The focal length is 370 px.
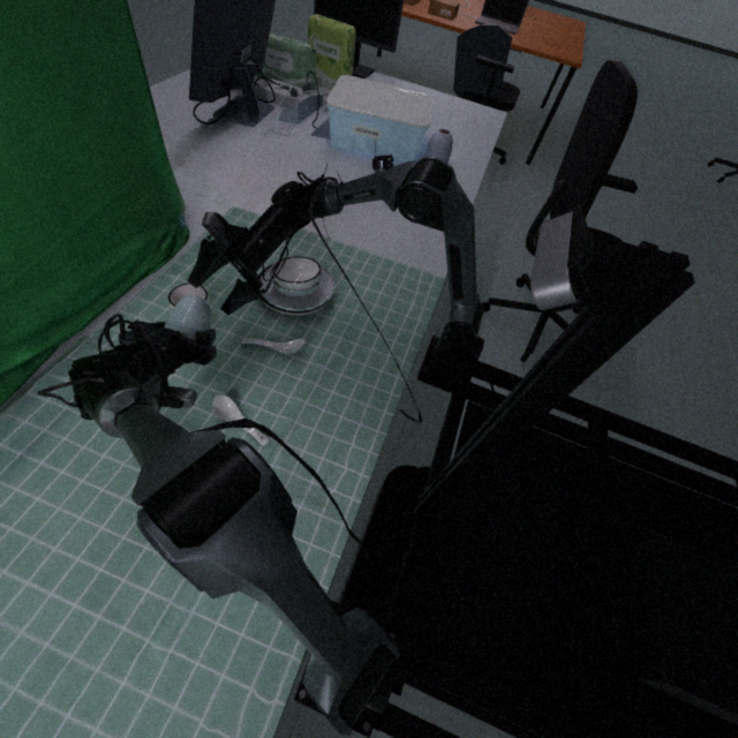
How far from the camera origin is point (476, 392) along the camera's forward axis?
2.794 feet

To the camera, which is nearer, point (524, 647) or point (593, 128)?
point (524, 647)

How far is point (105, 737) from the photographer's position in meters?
0.451

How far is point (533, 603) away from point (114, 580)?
2.193 ft

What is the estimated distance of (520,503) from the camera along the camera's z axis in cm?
74.0

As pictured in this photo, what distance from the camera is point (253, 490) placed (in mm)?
304

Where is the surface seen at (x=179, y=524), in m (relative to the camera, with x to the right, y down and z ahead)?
(-0.139, 0.114, 0.273)

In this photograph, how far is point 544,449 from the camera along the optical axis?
0.812 metres

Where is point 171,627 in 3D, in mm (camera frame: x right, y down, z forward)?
(-276, 361, 518)

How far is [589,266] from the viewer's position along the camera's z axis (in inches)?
9.08

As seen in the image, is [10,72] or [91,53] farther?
[91,53]

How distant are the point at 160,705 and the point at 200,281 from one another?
23.02 inches

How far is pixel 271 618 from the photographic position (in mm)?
542

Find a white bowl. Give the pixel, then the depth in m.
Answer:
[294,268], 0.910 m

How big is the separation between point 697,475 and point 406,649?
2.405ft

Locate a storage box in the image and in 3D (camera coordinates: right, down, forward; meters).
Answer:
(408, 110), at (0.143, -0.929, 1.333)

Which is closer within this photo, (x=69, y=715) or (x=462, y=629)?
(x=69, y=715)

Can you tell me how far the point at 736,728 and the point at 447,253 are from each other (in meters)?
0.880

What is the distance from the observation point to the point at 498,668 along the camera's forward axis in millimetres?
581
